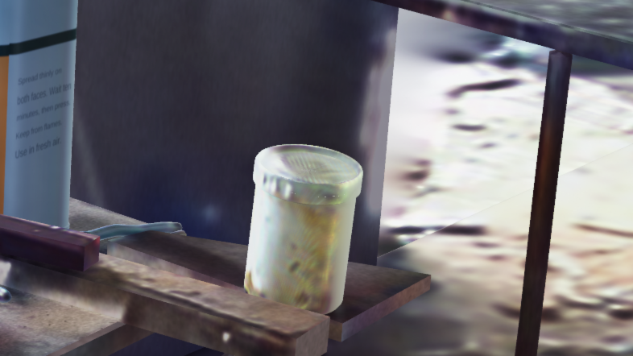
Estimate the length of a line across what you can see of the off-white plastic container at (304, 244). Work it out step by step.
True size ~ 8.3 cm
Opposite edges: (249, 236), (349, 251)
Size in pixels = sqrt((349 - 249)**2 + (251 - 236)**2) = 101 px
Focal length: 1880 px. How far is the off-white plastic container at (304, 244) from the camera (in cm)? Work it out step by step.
Depth = focal length * true size / size in pixels = 1880 * 8.3 / 101 = 154.5 cm
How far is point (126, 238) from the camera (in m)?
1.672
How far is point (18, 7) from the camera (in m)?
1.654
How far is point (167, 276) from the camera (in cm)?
158.9
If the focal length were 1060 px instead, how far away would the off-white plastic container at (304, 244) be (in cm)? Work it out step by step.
Depth = focal length * true size / size in pixels = 1060 * 8.3 / 101 = 87.1 cm
